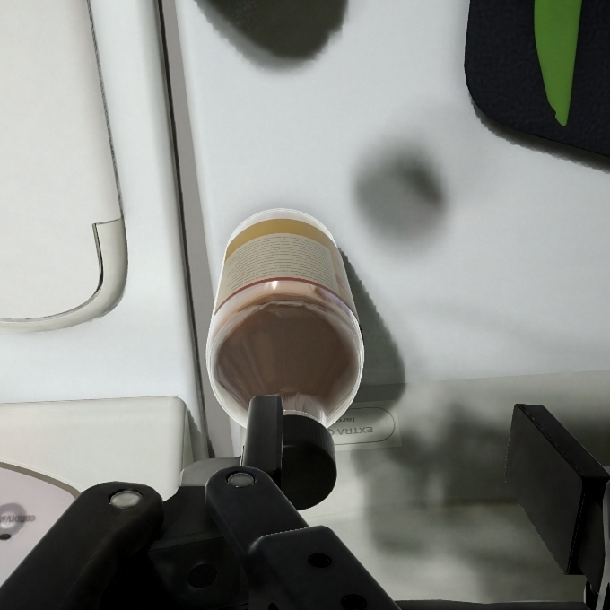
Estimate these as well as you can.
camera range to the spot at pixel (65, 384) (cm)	41.2
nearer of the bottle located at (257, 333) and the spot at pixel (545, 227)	bottle located at (257, 333)
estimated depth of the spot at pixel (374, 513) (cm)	37.7
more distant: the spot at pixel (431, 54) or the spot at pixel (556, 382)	spot at pixel (556, 382)
